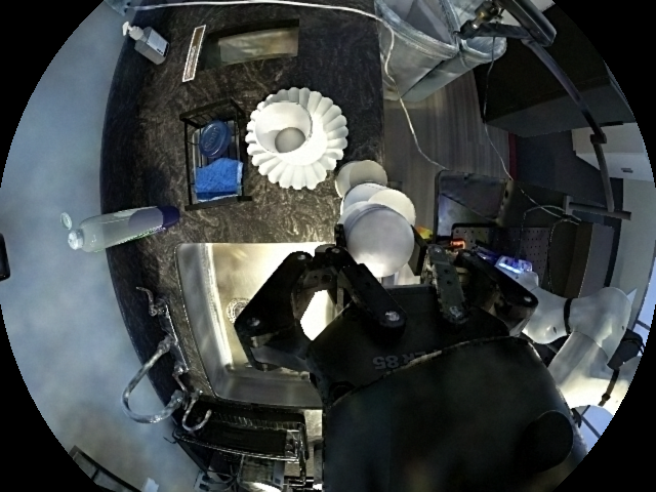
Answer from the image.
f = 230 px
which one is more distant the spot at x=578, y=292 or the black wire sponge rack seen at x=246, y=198 the spot at x=578, y=292
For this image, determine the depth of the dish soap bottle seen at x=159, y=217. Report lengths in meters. 0.355 meters
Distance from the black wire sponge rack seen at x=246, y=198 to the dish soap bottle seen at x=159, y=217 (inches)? 7.2 inches
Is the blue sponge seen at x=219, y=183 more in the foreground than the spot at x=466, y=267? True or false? false
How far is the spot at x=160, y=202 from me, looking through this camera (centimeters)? 42.9 centimeters
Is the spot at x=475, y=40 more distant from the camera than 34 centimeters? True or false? true
